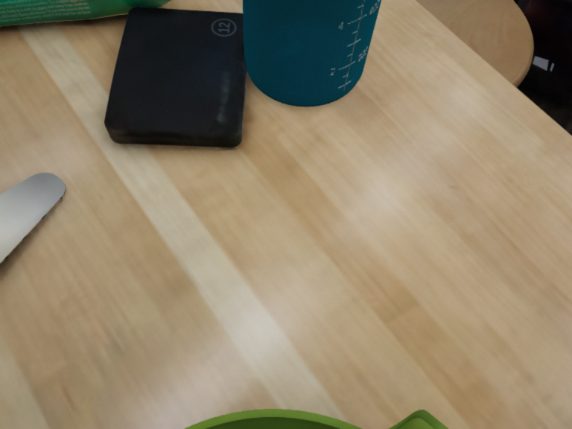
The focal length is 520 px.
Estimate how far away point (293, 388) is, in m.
0.298
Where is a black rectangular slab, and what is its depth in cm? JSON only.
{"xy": [170, 69], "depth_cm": 37.6}
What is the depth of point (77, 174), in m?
0.355
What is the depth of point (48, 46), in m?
0.405
